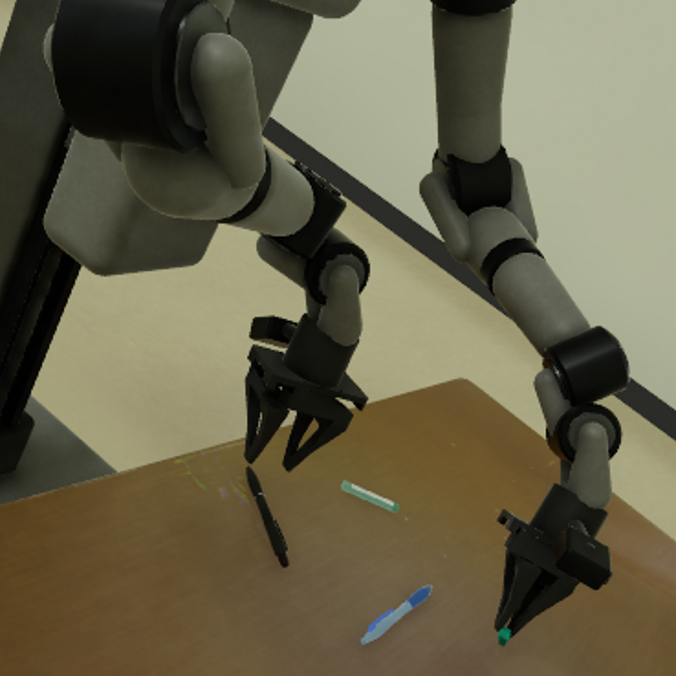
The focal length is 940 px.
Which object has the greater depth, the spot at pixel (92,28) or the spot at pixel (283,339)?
Comparing how far the spot at pixel (92,28) and the spot at pixel (283,339) are from the camera, the farther is the spot at pixel (283,339).
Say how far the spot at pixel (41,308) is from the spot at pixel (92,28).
distance from the spot at pixel (41,308) to the spot at pixel (92,28) is roughly 23.0 inches
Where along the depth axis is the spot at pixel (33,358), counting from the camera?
Measured from the camera, the spot at pixel (33,358) is 41.4 inches away.
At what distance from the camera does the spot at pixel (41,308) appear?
The distance between the lens and the spot at pixel (41,308) is 39.6 inches.
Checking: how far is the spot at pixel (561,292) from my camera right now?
From where the picture was taken, the spot at pixel (561,292) is about 36.3 inches away.
